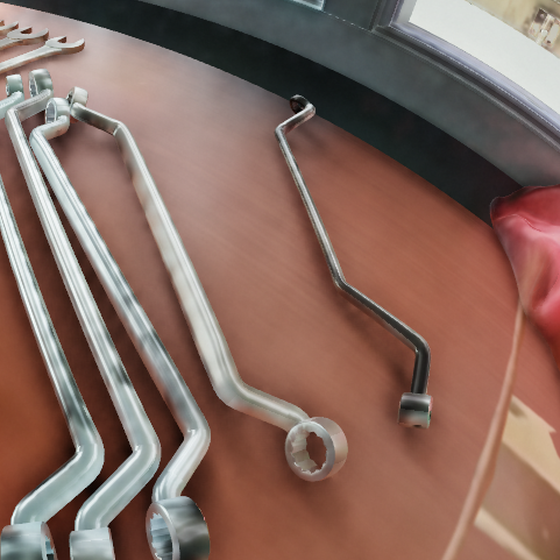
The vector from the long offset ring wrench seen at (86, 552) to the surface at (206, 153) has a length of 19.2 centimeters.
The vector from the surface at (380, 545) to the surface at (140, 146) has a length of 20.4 centimeters.
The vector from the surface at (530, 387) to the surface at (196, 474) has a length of 16.2 centimeters.
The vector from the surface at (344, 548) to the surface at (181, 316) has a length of 9.5 centimeters.
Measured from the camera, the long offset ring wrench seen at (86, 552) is 7.6 centimeters away.
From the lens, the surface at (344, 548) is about 11.5 centimeters away.
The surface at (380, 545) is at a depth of 11.9 centimeters.
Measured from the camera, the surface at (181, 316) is 15.1 centimeters away.
